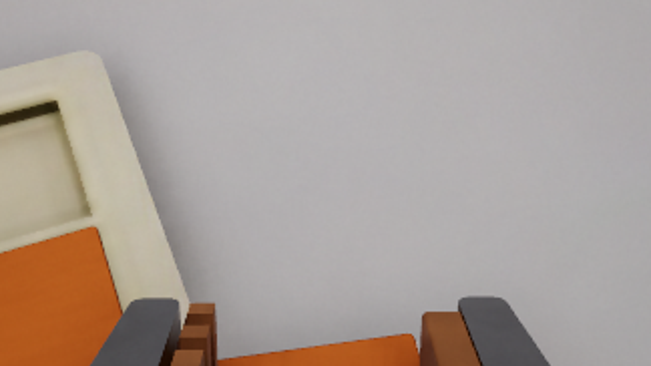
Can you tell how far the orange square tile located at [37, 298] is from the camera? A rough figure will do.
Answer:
12 cm, roughly.
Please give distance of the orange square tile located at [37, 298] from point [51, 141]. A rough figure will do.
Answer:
Around 3 cm.
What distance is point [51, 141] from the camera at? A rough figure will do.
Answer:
Depth: 14 cm.
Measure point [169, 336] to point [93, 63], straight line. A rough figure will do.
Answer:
That's roughly 9 cm.
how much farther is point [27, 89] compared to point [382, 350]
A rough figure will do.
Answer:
About 6 cm further away.
